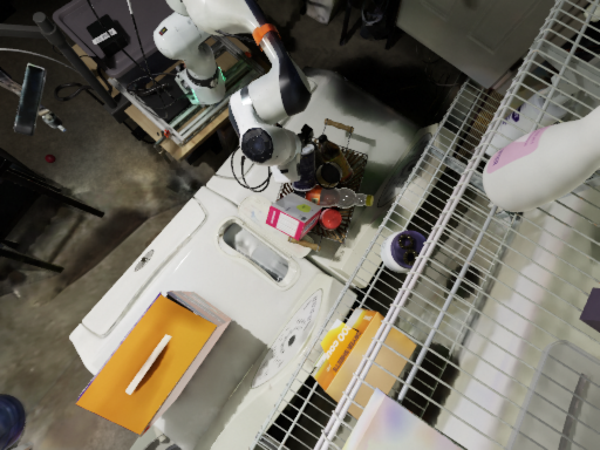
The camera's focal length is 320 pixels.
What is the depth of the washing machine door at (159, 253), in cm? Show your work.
True size ≈ 53.5 cm
Endpoints: (91, 330), (201, 207)
Size in pixels = √((201 - 91)² + (330 - 207)²) = 165 px
Distance = focal length × true size / size in pixels = 320 × 53.5 / 165 = 103.8 cm
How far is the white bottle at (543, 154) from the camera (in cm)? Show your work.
True size ≈ 8.6 cm
Endpoints: (534, 130), (561, 196)
Size in pixels = √((561 - 534)² + (196 - 130)²) = 71 px
Distance = focal length × true size / size in pixels = 320 × 8.6 / 71 = 38.8 cm
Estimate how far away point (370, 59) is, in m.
2.40
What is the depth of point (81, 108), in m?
2.14
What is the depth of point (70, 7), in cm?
128.8
